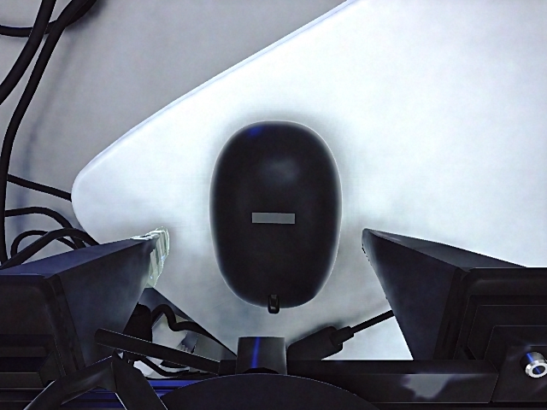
[request] How far away does the mouse at x=283, y=180 sit from the point where this was shot? Answer in a sentence.
[reply] The mouse at x=283, y=180 appears at a camera distance of 5.7 inches.
[request] depth of the black power cable at x=330, y=336
Answer in a sentence.
[reply] The camera's distance to the black power cable at x=330, y=336 comes out to 8.7 inches.
[request] The mouse at x=283, y=180 and point x=127, y=151: distance? Tell me briefly.
[reply] The mouse at x=283, y=180 and point x=127, y=151 are 3.2 inches apart.
